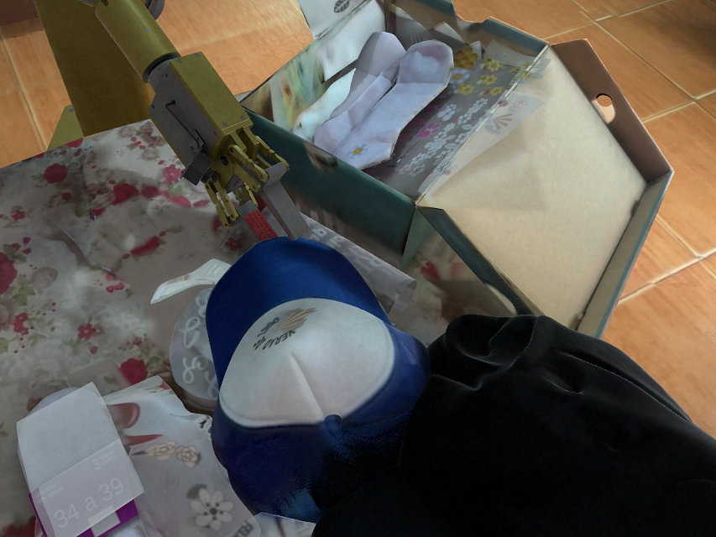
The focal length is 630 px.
Prompt: Guess how far the translucent strip near (212, 275) is from the lens. Answer in inches. Leave out the unit.
Response: 28.4

Prompt: Between the white daisy sock near (388, 57) and the white package near (73, 461), which is nearer the lens?
Response: white package

Prompt: Given point (414, 63) and point (527, 282), return the one closer to the camera.
Response: point (527, 282)

Prompt: Less than 40in from the camera: is that where point (352, 290) is?
Response: Yep

Prompt: Quick one: how much further out is point (342, 28) than point (134, 534) (inches)? Leave out the unit.
Response: 11.4

Prompt: What is the distance between the camera and point (170, 96) (inches)? Leave out the unit.
Response: 25.2

Prompt: Camera-to-point (529, 309) range (inches)? Leave out the unit.
Response: 25.7

Prompt: How distant is the translucent strip near (212, 275) from the white daisy sock near (388, 57) (inches)? Leave out the unit.
Response: 15.3

